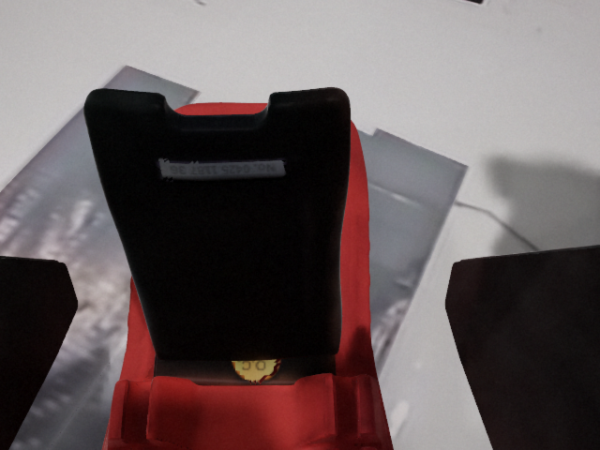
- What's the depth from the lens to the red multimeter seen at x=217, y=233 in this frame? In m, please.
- Approximately 0.119 metres
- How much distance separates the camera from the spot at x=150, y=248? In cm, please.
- Approximately 12.2 centimetres
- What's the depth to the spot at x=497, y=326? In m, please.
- Approximately 0.086 metres
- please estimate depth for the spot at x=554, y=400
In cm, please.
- Approximately 6.9 centimetres
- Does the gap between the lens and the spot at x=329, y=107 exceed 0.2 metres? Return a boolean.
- False
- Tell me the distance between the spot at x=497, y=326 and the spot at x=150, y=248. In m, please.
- Approximately 0.072 metres
